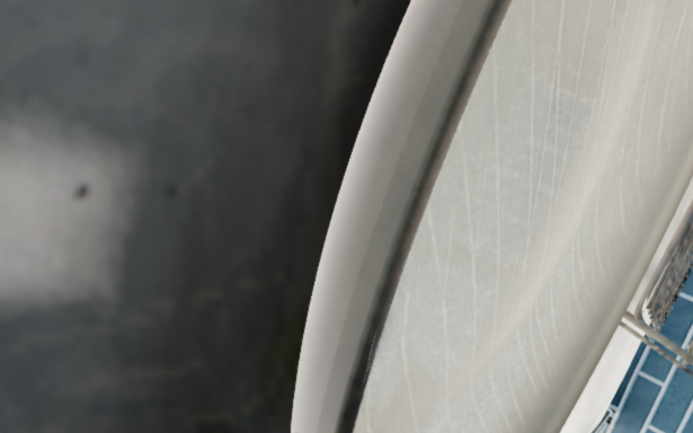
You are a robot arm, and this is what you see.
farther from camera (the surface at [473, 196] vs the surface at [25, 338]): The surface at [473, 196].
farther from camera (the surface at [517, 397] vs the surface at [325, 8]): The surface at [517, 397].
farther from camera (the surface at [123, 272] vs the surface at [685, 398]): The surface at [685, 398].
range the surface at [123, 272] to the surface at [25, 338]: 1.1 cm.
camera depth of the surface at [341, 281]: 6.0 cm.
